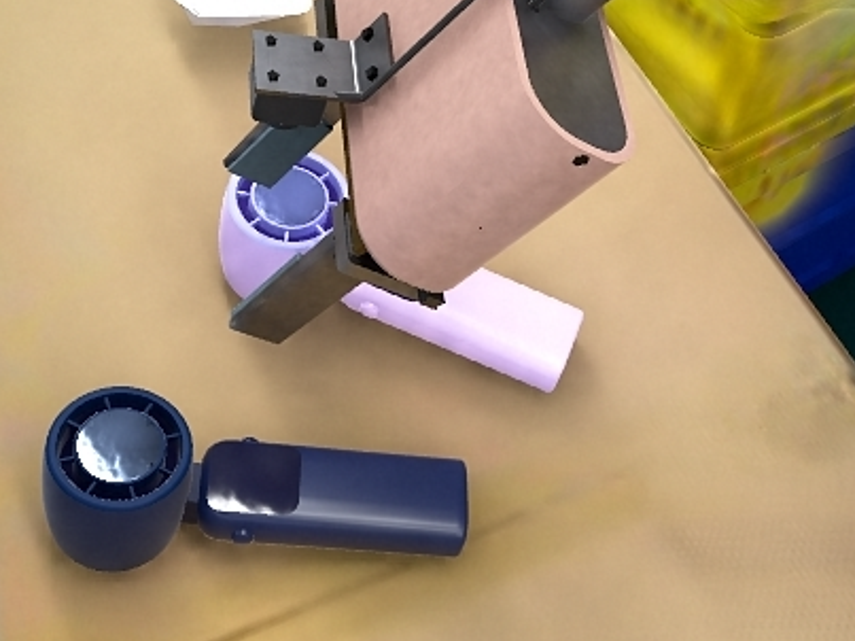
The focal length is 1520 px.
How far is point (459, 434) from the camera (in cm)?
64.4
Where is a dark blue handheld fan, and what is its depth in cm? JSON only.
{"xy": [94, 514], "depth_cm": 54.7}
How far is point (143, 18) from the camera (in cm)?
77.9
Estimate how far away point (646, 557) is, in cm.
61.7
